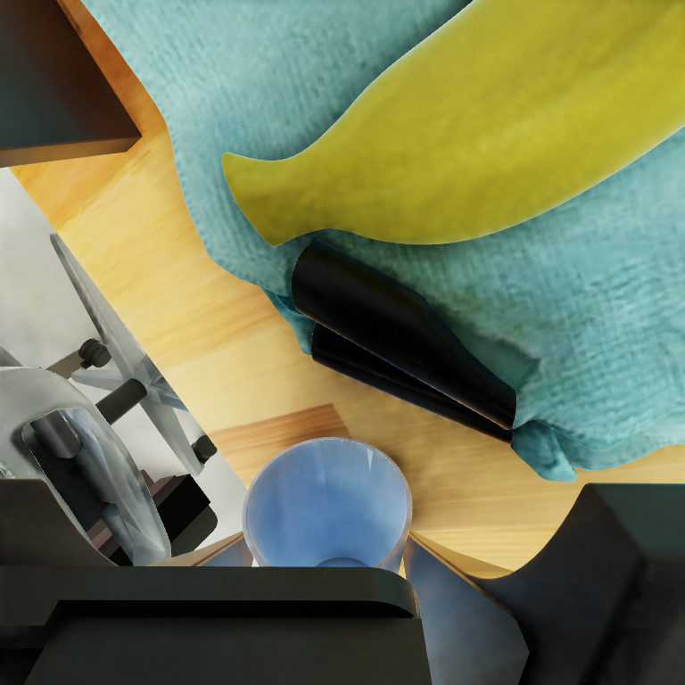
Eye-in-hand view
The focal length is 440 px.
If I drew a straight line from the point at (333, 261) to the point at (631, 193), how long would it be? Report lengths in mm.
54 mm
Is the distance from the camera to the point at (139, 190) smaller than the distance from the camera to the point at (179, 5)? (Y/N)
N
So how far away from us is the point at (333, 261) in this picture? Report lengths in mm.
87 mm
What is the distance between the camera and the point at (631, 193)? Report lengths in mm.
77 mm
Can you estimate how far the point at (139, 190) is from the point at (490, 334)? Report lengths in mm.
107 mm
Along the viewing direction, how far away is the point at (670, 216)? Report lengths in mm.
78 mm
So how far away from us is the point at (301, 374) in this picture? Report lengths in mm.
142 mm
